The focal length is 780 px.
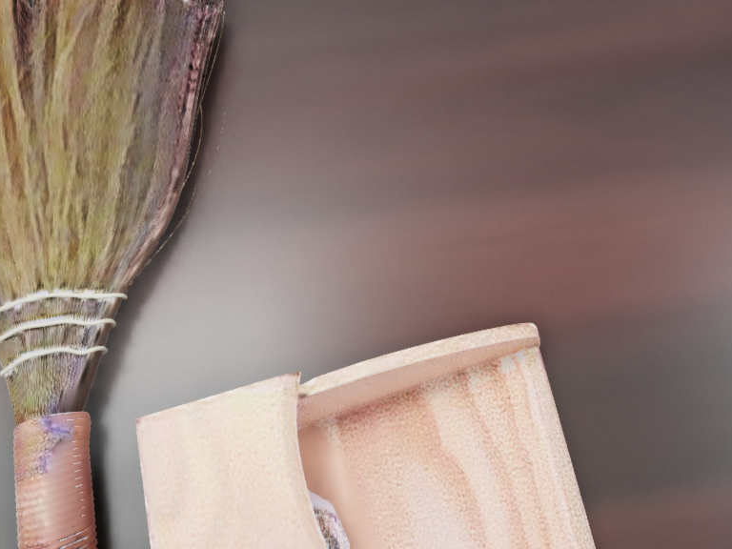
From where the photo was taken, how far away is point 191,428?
0.26 m

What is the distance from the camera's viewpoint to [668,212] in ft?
1.22

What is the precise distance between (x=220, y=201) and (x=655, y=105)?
22.0 centimetres

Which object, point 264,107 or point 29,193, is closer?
point 29,193

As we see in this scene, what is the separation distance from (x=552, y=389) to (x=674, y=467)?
0.194 ft

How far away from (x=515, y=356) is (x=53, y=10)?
0.849ft

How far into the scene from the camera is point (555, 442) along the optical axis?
1.078 feet

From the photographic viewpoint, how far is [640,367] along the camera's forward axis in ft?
1.14

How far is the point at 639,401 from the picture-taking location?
13.43 inches

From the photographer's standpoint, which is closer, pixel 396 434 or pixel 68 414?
pixel 68 414

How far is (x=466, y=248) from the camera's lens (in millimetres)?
359

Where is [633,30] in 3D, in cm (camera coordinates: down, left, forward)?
(-12.6, -13.8, 40.7)

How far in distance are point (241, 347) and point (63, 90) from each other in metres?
0.14

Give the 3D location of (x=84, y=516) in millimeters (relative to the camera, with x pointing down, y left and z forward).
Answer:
(91, 106, 288)

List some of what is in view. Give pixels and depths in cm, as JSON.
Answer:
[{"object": "broom", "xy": [50, 144], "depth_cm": 33.0}]

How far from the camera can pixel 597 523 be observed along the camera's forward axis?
32.3 cm

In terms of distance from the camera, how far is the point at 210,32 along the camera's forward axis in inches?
14.38
